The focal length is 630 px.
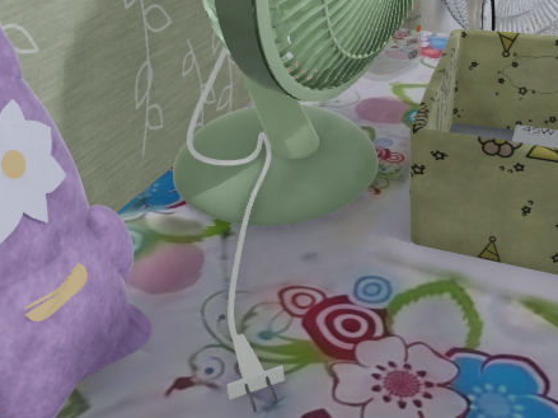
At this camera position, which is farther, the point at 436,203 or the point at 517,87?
the point at 517,87

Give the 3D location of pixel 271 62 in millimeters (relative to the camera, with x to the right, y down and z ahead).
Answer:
(-4, -82, 350)

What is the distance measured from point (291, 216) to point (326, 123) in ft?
0.358

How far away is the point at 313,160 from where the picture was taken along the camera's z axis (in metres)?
0.518

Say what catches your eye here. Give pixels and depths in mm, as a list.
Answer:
- cartoon fabric storage box [468, 93]: 587 mm

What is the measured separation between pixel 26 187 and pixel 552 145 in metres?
0.404

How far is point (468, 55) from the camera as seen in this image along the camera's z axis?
56.6 centimetres

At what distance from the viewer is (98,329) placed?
1.240ft

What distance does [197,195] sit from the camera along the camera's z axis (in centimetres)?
52.1

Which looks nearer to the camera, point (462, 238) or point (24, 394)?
point (24, 394)

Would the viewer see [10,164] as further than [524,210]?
No

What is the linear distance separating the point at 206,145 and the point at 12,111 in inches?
9.34

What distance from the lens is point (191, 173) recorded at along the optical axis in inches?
21.07

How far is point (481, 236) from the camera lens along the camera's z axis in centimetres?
44.3

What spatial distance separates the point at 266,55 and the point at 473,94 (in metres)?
0.310

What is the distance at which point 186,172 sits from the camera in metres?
0.541

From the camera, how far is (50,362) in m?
0.341

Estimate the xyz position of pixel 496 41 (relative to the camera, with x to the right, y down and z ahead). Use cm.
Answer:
(19.3, -14.9, 54.8)
